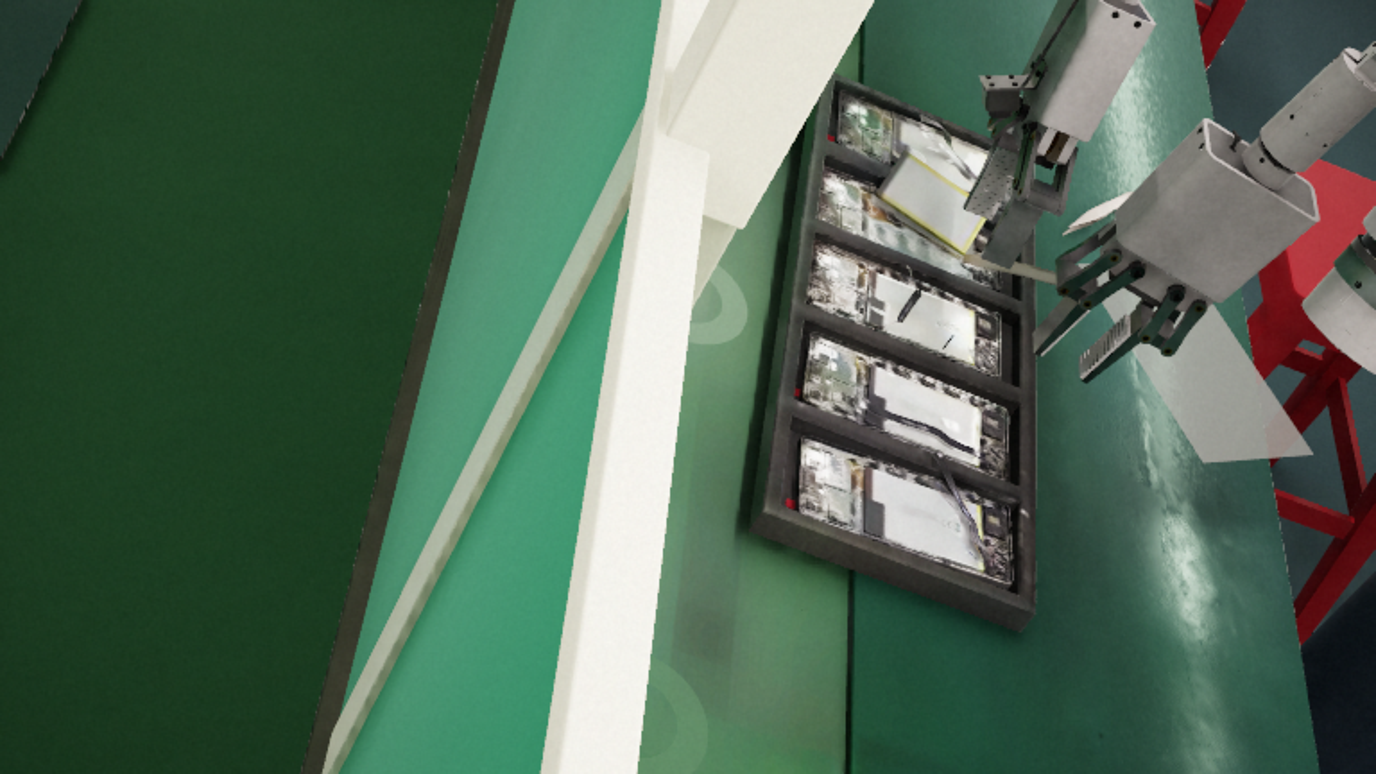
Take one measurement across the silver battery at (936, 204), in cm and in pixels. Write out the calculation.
Real size ≈ 8.4 cm
Endpoints: (889, 172), (978, 233)
Size in the image = √((978 - 889)² + (233 - 172)²) = 108 px
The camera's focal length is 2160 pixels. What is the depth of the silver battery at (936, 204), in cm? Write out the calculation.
Distance = focal length × real size / size in the image = 2160 × 8.4 / 108 = 168.0 cm
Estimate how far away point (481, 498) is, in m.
0.977
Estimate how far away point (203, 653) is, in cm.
118.7
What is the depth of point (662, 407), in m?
0.729
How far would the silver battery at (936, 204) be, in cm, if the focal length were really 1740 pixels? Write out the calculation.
Distance = focal length × real size / size in the image = 1740 × 8.4 / 108 = 135.3 cm
